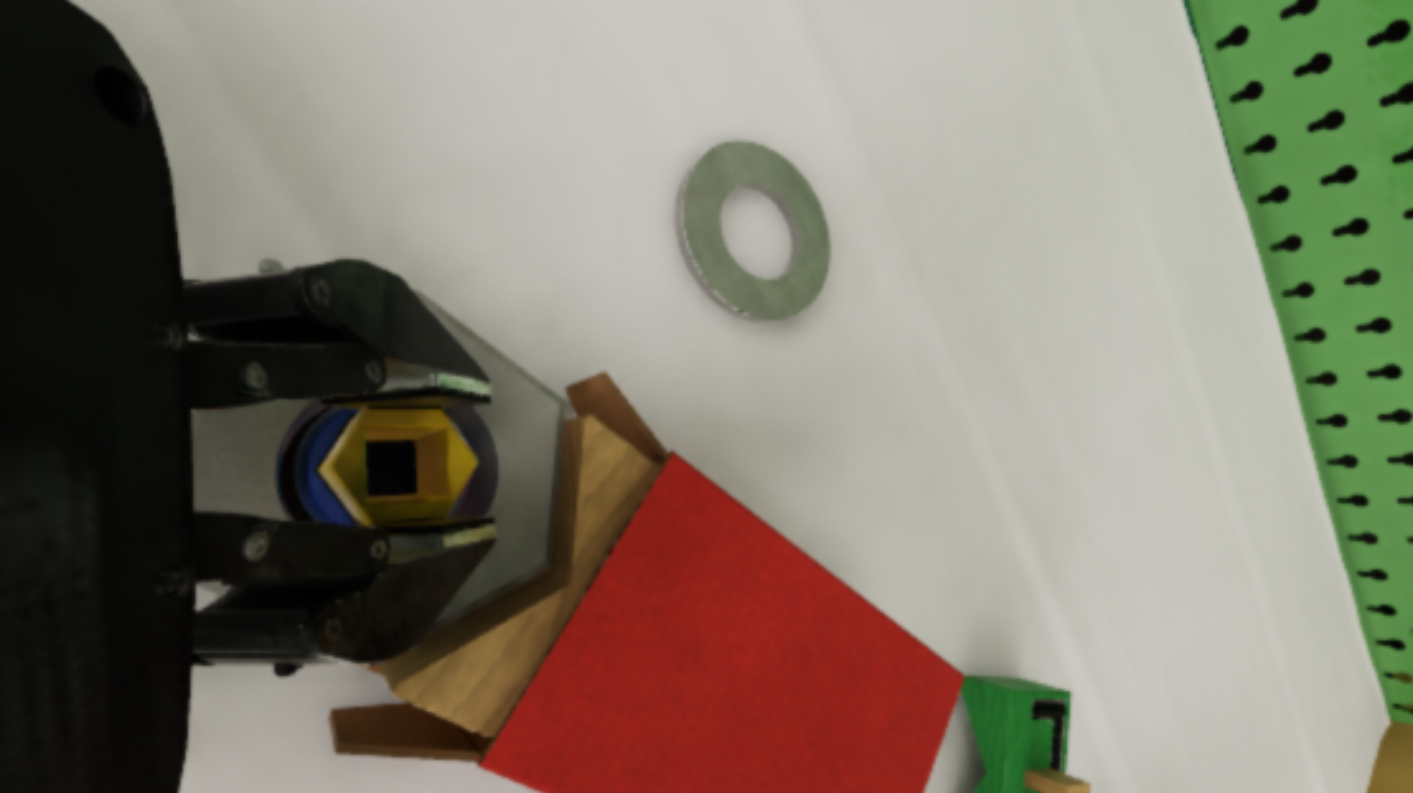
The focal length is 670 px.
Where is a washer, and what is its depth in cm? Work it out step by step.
Location: (702, 265)
Edges: (711, 150), (794, 314)
Apparent size = √((794 − 711)² + (314 − 150)²) = 184 px
Actual size ≈ 8.0 cm
Depth = focal length × actual size ÷ apparent size = 670 × 8.0 ÷ 184 = 29.1 cm
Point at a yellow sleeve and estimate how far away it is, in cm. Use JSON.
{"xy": [448, 448], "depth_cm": 15.0}
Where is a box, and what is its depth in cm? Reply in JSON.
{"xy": [753, 657], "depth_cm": 21.8}
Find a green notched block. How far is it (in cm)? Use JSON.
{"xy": [997, 707], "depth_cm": 35.2}
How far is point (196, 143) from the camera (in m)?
0.20
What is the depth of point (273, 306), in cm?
9.9
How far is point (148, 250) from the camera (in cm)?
6.7
